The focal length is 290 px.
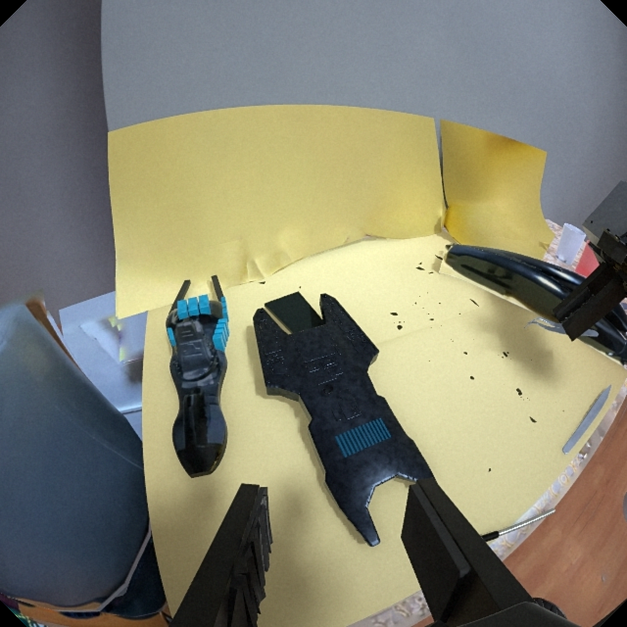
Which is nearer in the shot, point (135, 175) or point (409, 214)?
point (135, 175)

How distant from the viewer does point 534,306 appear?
1.102 feet

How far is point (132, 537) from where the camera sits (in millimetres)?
222

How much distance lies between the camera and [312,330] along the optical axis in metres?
0.26

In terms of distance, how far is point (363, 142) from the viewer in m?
0.40

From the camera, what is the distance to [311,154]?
1.245 ft

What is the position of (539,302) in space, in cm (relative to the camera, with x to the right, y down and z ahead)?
(32.1, -1.6, 33.0)

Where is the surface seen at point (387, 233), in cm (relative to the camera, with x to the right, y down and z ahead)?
(12.9, -13.9, 48.6)

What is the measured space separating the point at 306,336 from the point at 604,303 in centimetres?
29.2

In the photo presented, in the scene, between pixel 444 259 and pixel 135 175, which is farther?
pixel 444 259

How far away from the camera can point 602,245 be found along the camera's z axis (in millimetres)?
163

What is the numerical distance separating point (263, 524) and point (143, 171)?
15.55 inches

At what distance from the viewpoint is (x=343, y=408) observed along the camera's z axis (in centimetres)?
20.7

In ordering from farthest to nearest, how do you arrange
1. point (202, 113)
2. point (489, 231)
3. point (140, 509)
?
point (489, 231)
point (202, 113)
point (140, 509)

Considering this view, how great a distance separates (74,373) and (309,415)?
0.37 m

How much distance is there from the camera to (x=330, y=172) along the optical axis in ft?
1.34

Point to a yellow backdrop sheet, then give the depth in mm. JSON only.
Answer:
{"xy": [209, 184], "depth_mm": 351}

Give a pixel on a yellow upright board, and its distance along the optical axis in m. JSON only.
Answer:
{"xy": [491, 193], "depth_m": 0.548}

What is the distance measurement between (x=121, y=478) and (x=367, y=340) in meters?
0.33

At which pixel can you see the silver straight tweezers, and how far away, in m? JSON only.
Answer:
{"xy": [595, 407], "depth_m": 0.207}
